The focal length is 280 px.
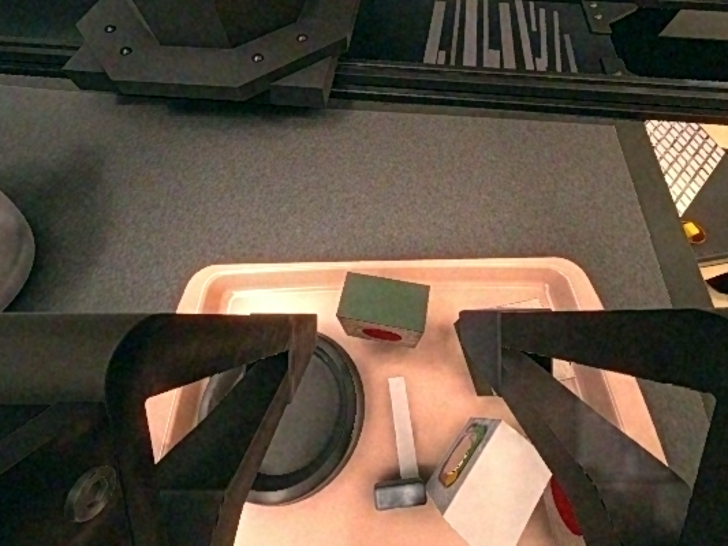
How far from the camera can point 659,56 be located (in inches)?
39.30

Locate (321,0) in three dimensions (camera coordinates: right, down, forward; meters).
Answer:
(-0.032, -0.210, 0.218)

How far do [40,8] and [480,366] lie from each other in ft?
1.696

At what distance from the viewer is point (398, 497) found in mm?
110

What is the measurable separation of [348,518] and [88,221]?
0.750 feet

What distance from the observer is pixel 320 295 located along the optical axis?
0.520 feet

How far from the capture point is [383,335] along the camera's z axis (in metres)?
0.127

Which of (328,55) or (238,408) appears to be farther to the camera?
(328,55)

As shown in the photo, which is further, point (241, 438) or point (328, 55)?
point (328, 55)

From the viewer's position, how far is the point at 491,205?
183 mm

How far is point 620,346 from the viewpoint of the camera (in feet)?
0.143

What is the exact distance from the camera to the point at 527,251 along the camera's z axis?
0.168 m

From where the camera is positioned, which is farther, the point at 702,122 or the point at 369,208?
the point at 702,122

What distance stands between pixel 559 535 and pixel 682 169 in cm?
67.9

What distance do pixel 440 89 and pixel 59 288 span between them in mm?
281

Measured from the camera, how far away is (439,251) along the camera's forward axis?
0.170 meters

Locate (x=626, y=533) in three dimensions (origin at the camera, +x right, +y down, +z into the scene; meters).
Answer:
(0.044, 0.044, 0.046)
